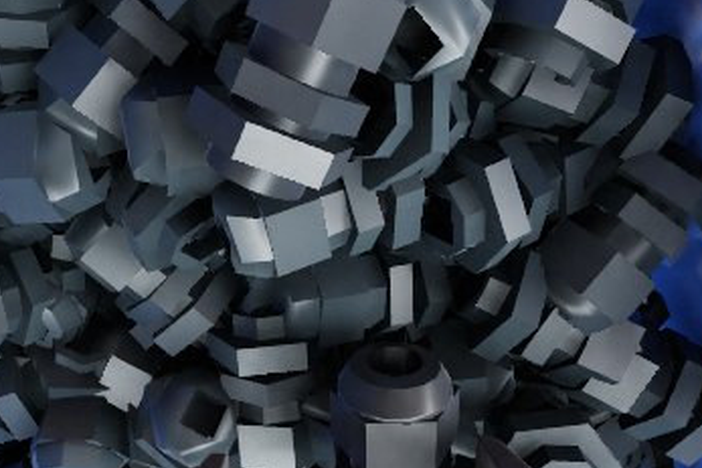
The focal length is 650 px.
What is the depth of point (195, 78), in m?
0.097
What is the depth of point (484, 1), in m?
0.088
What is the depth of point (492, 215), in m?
0.100
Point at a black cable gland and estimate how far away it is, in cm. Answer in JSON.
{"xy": [401, 424], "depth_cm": 9.6}
